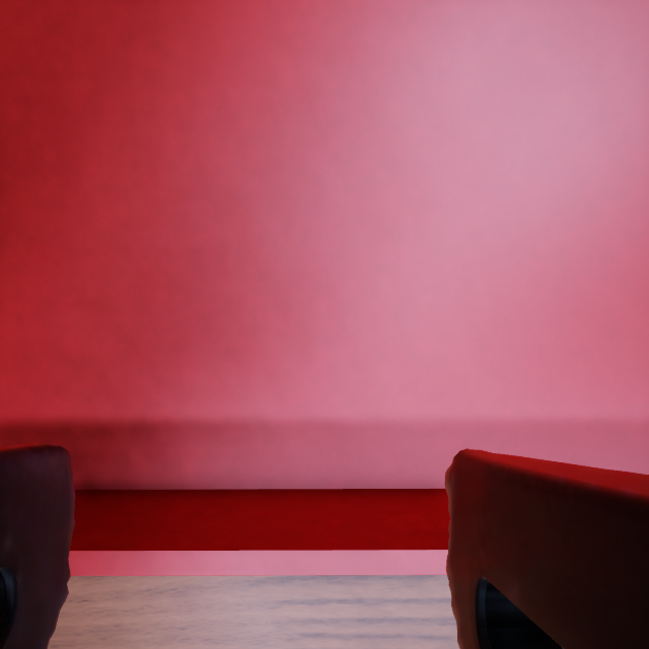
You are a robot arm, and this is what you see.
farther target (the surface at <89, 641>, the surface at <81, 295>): surface at <89, 641>
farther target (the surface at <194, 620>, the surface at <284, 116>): surface at <194, 620>
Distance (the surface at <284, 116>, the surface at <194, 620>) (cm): 17.0
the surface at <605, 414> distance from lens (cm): 22.5
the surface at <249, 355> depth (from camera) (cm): 22.1
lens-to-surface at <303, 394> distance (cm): 22.4
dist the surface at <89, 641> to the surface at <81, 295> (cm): 12.4
